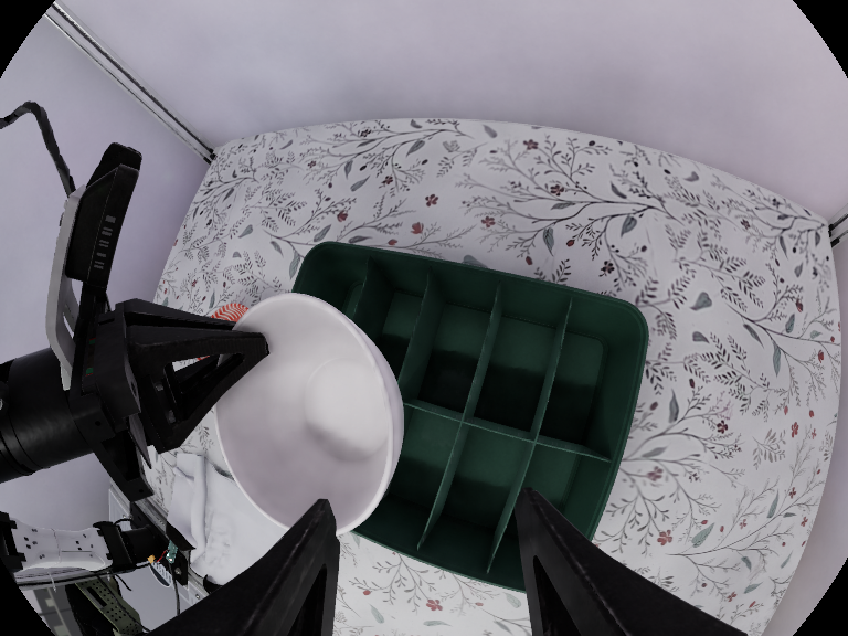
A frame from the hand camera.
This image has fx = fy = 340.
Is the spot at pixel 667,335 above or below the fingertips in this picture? above
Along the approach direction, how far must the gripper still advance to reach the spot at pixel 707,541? 4.3 cm
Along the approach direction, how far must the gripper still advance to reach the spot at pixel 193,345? 5.5 cm
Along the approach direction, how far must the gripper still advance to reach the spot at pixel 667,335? 18.7 cm
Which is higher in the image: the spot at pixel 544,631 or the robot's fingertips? the robot's fingertips
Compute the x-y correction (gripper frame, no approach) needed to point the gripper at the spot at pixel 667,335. right by 24.8 cm, then down by 2.8 cm
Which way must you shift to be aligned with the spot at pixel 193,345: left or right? left
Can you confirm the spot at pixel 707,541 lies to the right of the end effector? yes
